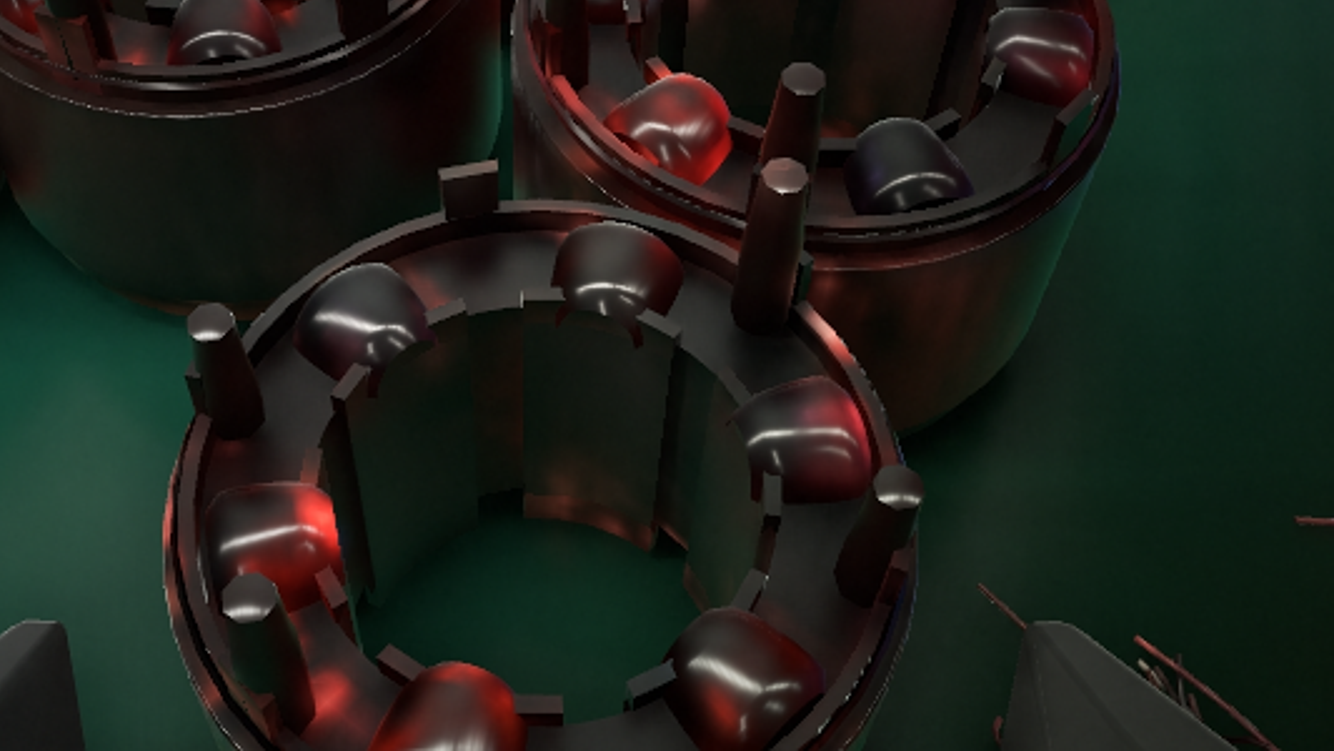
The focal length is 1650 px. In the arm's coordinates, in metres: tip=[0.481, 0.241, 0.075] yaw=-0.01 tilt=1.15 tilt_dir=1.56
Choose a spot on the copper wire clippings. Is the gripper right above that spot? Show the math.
Copper wire clippings: at (1155, 679)
Going straight down, the gripper lands: below the image
Gap right in the image ≈ 0.049 m
Gap up in the image ≈ 0.008 m
Image right, in the arm's axes = (cos(yaw), sin(yaw)) = (cos(-0.01), sin(-0.01)) = (1.000, -0.010)
Image up, in the arm's axes = (-sin(yaw), cos(yaw)) = (0.010, 1.000)
Move = gap right × image right + gap up × image up = 0.049 × (1.000, -0.010) + 0.008 × (0.010, 1.000) = (0.049, 0.008) m
New position = tip + move = (0.481, 0.241) + (0.049, 0.008) = (0.530, 0.249) m
Length of the move = √(0.049² + 0.008²) = 0.050 m
Lined up (within 0.02 m)? 0.050 ≥ 0.02, so no
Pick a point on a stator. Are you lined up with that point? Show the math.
Stator: at (641, 366)
Going straight down, the gripper lands: below the image
Gap right in the image ≈ 0.007 m
Gap up in the image ≈ 0.020 m
Image right, in the arm's axes = (cos(yaw), sin(yaw)) = (cos(-0.01), sin(-0.01)) = (1.000, -0.010)
Image up, in the arm's axes = (-sin(yaw), cos(yaw)) = (0.010, 1.000)
Move = gap right × image right + gap up × image up = 0.007 × (1.000, -0.010) + 0.020 × (0.010, 1.000) = (0.007, 0.020) m
New position = tip + move = (0.481, 0.241) + (0.007, 0.020) = (0.488, 0.261) m
Length of the move = √(0.007² + 0.020²) = 0.021 m
Lined up (within 0.02 m)? 0.021 ≥ 0.02, so no
